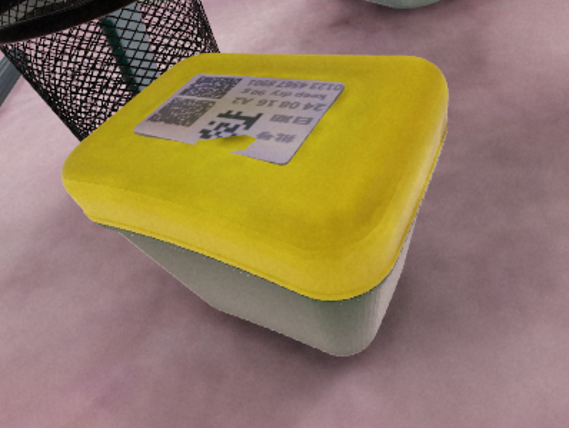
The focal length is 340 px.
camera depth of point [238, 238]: 6 cm
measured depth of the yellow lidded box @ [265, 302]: 9 cm
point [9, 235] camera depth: 22 cm
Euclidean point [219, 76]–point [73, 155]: 4 cm
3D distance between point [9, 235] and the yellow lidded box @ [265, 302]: 21 cm
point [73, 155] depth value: 9 cm
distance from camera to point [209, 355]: 13 cm
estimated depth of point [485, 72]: 22 cm
